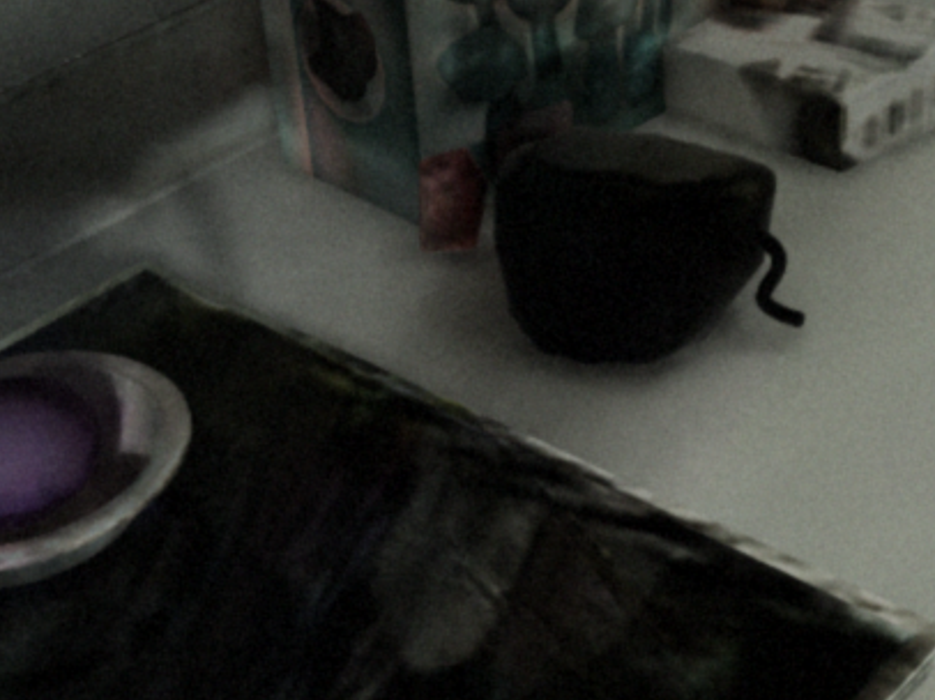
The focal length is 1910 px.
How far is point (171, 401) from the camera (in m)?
0.872
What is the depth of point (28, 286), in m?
1.058
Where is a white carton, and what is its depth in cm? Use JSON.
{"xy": [754, 77], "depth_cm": 110.8}
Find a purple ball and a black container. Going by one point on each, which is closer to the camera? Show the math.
Purple ball: at (10, 431), depth: about 82.6 cm
Black container: at (583, 252), depth: about 91.6 cm
Depths: 82.6 < 91.6
Closer: purple ball
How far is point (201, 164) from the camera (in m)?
1.156
